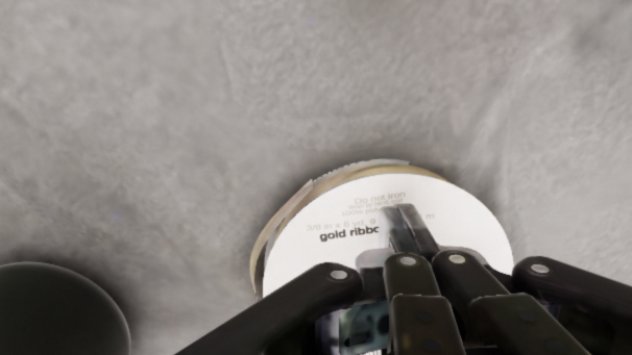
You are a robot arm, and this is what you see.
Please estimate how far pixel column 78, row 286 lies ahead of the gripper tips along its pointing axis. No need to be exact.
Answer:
2 cm from the fingertips.
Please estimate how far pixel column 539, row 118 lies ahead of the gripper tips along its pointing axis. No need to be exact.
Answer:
3 cm from the fingertips.
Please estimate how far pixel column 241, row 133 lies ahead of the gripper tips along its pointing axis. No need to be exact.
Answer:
4 cm from the fingertips.
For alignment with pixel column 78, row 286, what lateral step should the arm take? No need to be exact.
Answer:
That's 12 cm to the left.
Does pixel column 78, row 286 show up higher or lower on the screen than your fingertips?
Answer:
Pixel column 78, row 286 is lower in the photo.
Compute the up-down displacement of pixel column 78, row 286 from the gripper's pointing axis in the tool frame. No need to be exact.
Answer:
I'd say 3 cm down.
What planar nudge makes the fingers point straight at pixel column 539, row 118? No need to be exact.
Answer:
I'd say 6 cm to the right and 3 cm up.
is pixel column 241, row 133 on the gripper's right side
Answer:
no
